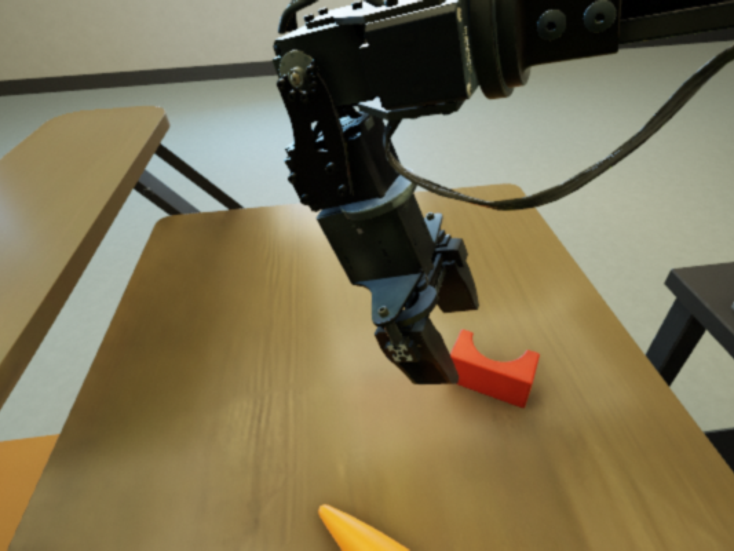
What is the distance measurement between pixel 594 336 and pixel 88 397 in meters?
0.401

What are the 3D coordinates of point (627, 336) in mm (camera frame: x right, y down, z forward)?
(213, 50, 364)

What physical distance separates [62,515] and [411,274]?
261mm

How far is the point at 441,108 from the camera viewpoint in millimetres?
152

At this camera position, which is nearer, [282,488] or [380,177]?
[380,177]

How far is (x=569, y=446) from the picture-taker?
0.969 feet

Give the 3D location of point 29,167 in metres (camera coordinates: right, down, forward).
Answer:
(-0.268, -0.086, 0.363)

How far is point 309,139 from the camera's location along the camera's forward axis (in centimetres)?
19.9

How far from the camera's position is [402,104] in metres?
0.156

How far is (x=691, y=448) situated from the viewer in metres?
0.290

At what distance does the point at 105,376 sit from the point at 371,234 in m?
0.268

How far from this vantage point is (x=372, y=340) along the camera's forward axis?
14.75 inches

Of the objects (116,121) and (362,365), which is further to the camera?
(116,121)

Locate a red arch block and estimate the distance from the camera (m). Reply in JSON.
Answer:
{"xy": [467, 362], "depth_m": 0.316}

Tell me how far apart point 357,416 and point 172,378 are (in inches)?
5.95

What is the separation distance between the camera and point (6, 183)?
13.51 inches

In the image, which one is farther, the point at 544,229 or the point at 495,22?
the point at 544,229

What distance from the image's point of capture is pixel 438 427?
31.1 cm
